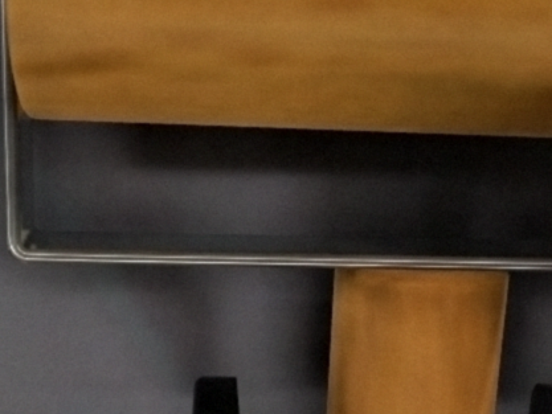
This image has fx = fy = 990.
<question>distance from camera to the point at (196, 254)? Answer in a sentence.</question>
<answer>The estimated depth of the point at (196, 254) from the camera is 0.144 m.</answer>
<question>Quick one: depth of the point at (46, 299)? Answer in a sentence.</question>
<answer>From where the picture was taken, the point at (46, 299) is about 0.171 m away.</answer>
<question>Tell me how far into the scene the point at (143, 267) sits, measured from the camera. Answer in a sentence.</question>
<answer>The distance from the camera to the point at (143, 267) is 0.171 m.</answer>
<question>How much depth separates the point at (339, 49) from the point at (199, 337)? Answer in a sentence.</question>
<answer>The front-to-back separation from the point at (339, 49) back to the point at (199, 337) is 0.047 m.</answer>
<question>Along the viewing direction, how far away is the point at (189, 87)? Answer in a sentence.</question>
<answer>The distance between the lens and the point at (189, 87) is 0.131 m.</answer>
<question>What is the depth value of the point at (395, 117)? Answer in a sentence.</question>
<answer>Along the camera's viewing axis, the point at (395, 117) is 0.138 m out.</answer>
